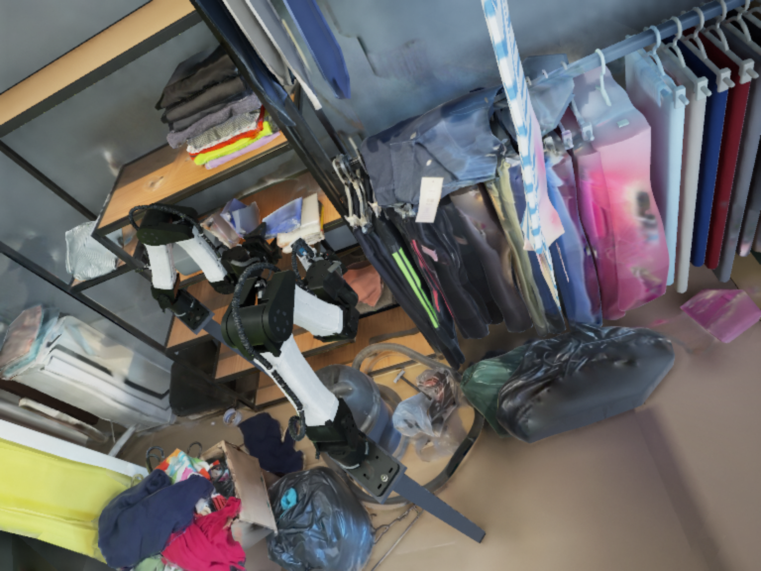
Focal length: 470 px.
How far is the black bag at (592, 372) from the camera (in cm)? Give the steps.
Real size ≈ 62.7 cm
Endpoints: (497, 403), (672, 347)
Apparent size = √((672 − 497)² + (403 − 347)²) = 184 px
Depth = focal length × real size / apparent size = 470 × 62.7 / 184 = 160.2 cm
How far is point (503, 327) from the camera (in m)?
2.045
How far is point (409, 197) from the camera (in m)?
1.157
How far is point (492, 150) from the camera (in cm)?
114.4
